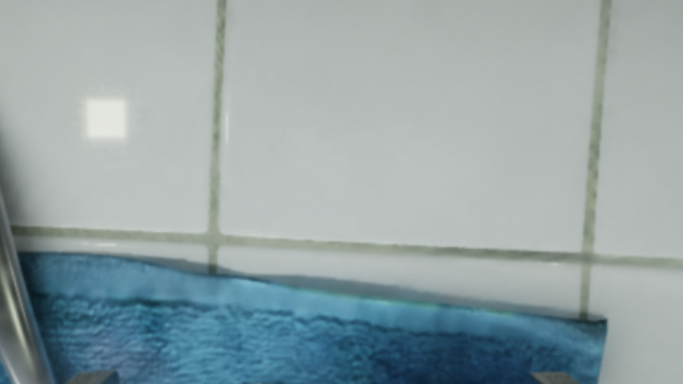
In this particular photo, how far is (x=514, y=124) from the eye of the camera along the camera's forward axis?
0.244m

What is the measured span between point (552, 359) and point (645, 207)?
0.174 feet

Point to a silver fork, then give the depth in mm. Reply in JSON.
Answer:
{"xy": [17, 329], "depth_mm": 224}

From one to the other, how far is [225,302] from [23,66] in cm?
9.0

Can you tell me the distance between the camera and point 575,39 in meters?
0.243

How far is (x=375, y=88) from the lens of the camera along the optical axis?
0.242 m

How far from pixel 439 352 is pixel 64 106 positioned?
131mm

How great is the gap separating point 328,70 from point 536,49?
0.061m

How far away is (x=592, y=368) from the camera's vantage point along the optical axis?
24.5 cm

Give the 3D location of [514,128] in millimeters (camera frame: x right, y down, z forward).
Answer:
(51, -19, 244)

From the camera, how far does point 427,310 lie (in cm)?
24.2

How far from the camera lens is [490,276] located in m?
0.247

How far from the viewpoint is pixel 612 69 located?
0.244m

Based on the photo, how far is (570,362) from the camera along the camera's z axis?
244mm

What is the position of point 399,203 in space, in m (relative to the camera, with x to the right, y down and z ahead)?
(0.017, 0.003, 0.244)
